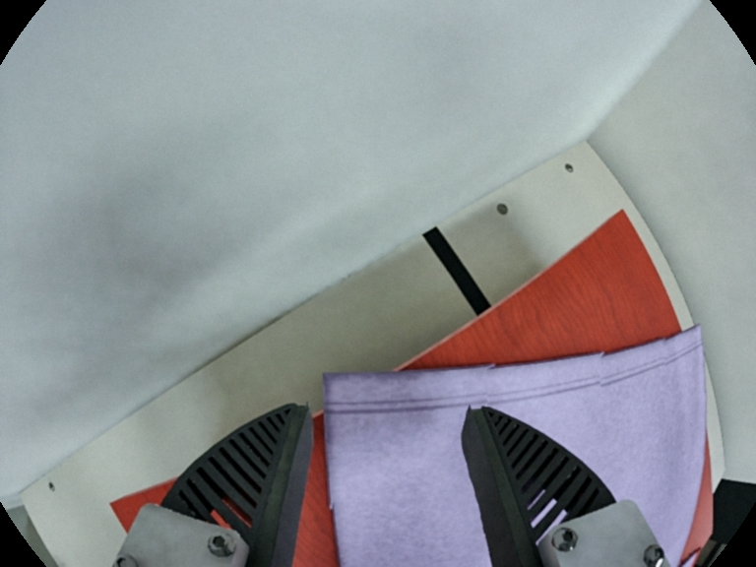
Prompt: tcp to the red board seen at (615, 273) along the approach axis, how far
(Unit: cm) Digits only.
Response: 7.4

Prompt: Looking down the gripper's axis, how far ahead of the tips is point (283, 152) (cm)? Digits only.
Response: 0.9

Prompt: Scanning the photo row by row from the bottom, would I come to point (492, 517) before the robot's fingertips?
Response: yes

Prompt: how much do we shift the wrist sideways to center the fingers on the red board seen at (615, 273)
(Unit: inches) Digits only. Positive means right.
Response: 6.4

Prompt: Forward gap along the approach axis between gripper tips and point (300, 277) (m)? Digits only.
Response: 0.098

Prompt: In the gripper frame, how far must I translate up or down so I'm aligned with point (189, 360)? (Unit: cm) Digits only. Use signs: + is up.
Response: -3.1

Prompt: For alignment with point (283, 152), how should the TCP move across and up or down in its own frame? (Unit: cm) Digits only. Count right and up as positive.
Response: [-3.4, 10.0]

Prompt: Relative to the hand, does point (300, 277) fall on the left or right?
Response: left

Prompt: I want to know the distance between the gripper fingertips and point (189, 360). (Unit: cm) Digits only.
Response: 17.2

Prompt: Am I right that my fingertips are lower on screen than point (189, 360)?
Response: yes

